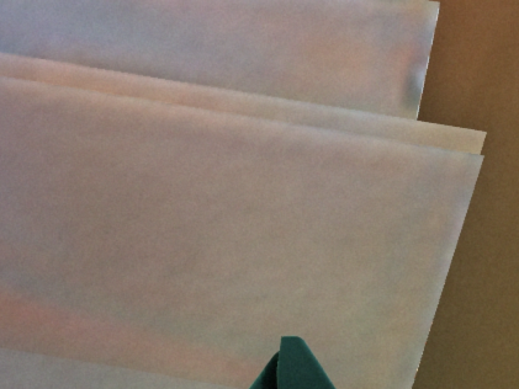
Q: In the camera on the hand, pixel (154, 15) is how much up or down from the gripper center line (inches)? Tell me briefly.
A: 1.7 inches up.
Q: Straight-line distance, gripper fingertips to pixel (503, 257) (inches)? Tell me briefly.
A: It's 4.4 inches.
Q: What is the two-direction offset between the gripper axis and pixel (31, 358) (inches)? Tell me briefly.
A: The gripper should go 2.1 inches left and 0.8 inches down.
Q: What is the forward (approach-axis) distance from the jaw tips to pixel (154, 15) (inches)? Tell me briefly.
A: Roughly 2.4 inches ahead of the tips.
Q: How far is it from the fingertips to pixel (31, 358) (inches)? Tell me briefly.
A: About 2.6 inches from pixel (31, 358).
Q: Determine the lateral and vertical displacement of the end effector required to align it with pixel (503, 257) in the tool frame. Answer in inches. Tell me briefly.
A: It's 2.4 inches right and 1.1 inches down.
